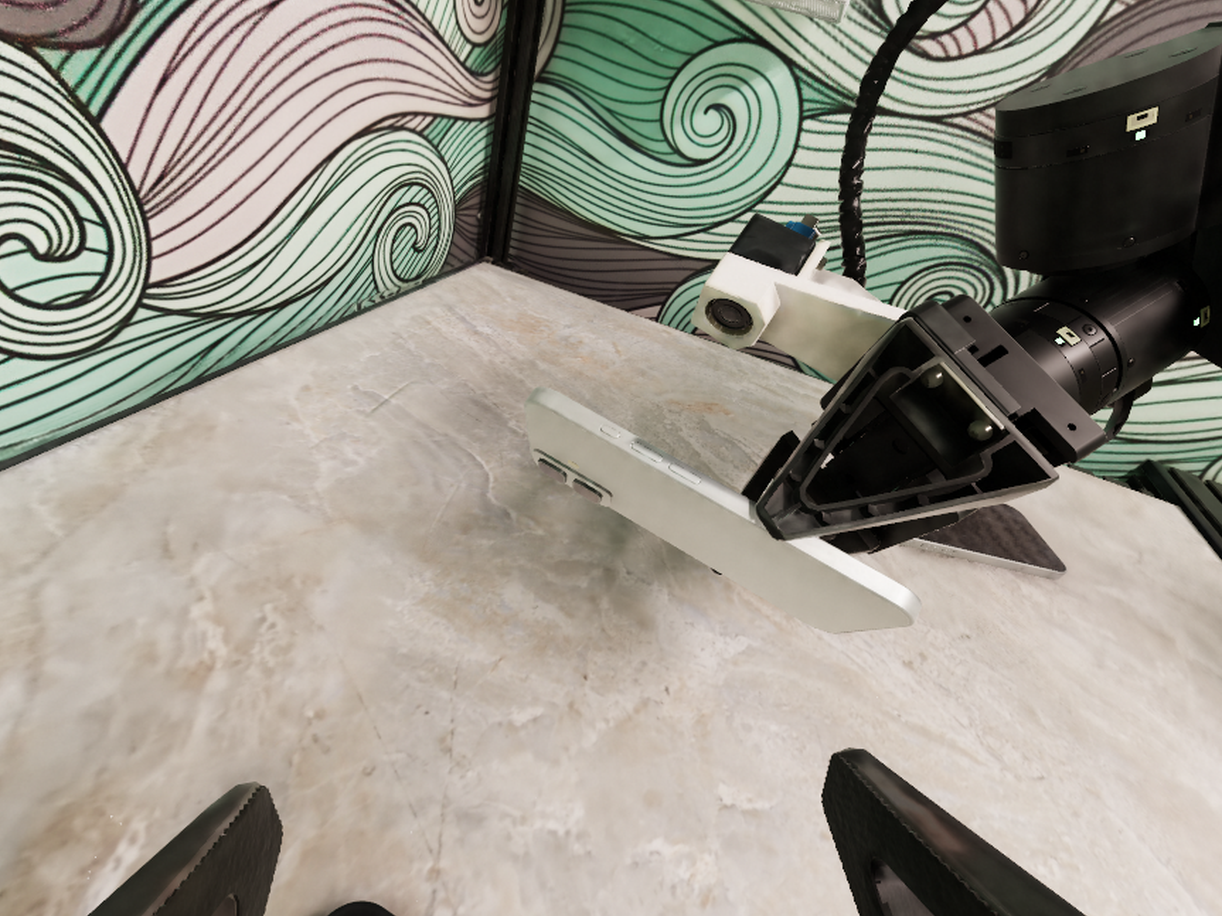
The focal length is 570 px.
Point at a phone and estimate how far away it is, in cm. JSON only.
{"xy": [830, 598], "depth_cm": 19.6}
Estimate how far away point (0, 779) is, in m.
0.187
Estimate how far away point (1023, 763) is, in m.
0.262
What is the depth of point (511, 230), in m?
0.702
